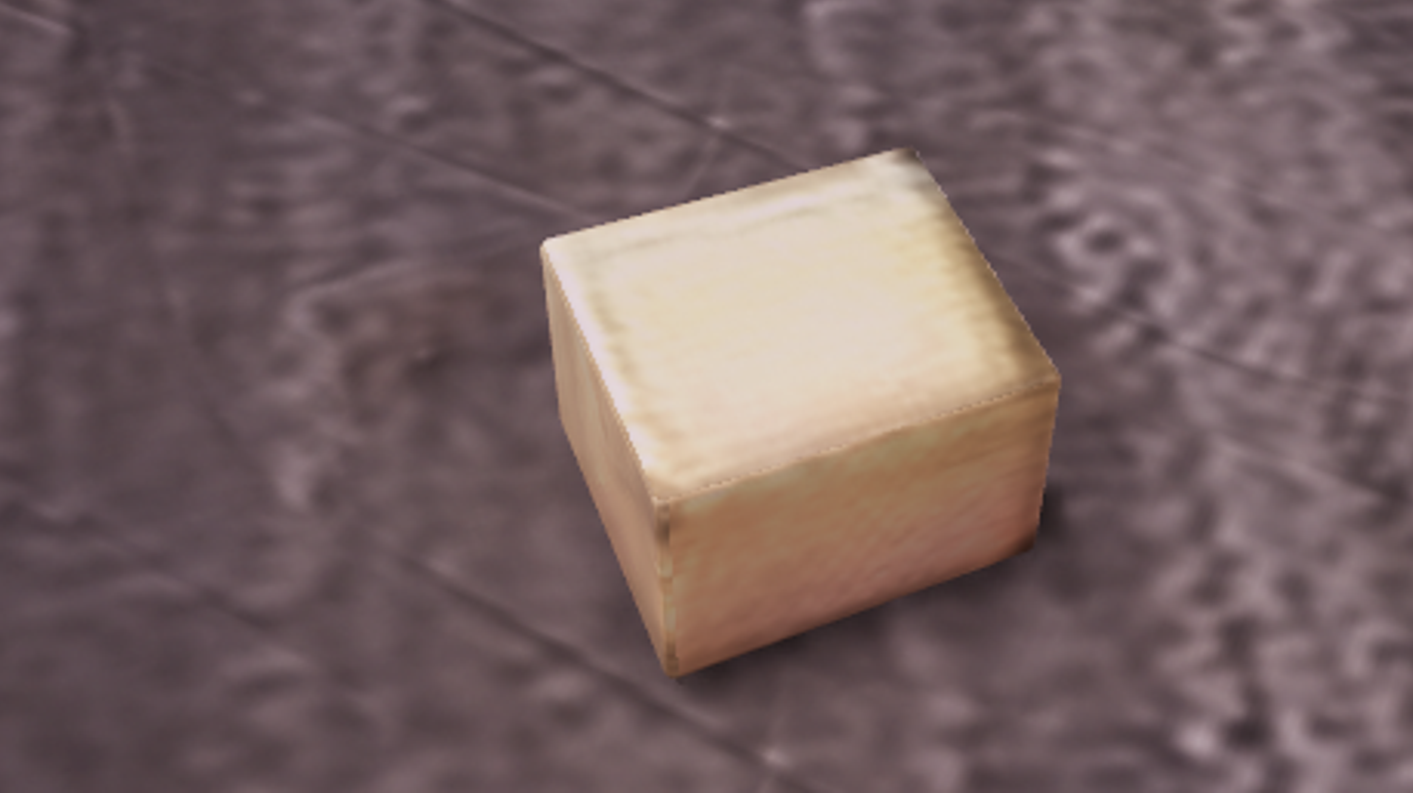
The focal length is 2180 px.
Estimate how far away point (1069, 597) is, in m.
0.32
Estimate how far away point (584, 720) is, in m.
0.30
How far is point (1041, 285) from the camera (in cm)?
36.1
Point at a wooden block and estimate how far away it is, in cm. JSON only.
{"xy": [698, 405], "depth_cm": 28.6}
